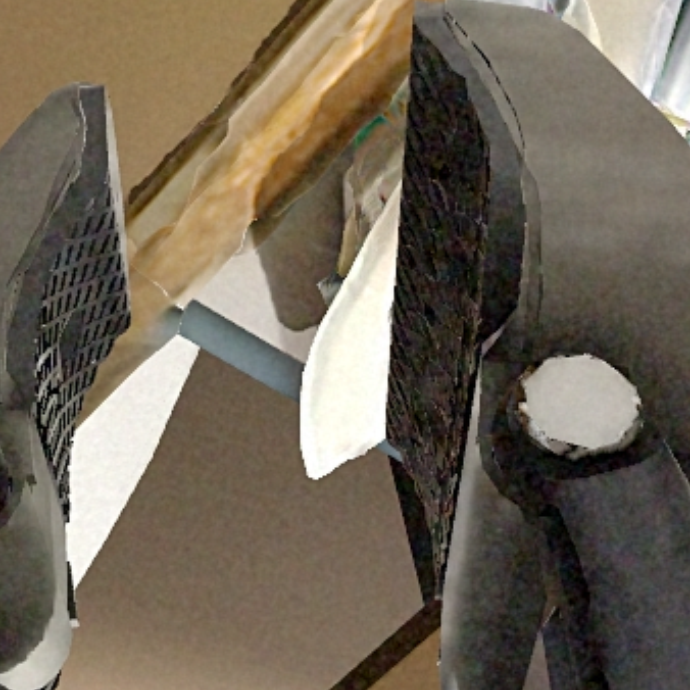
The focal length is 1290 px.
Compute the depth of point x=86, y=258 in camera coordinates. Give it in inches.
4.4 inches

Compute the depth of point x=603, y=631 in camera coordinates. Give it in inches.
2.9 inches

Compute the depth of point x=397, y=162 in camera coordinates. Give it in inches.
12.5 inches

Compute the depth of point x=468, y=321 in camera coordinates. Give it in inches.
4.0 inches

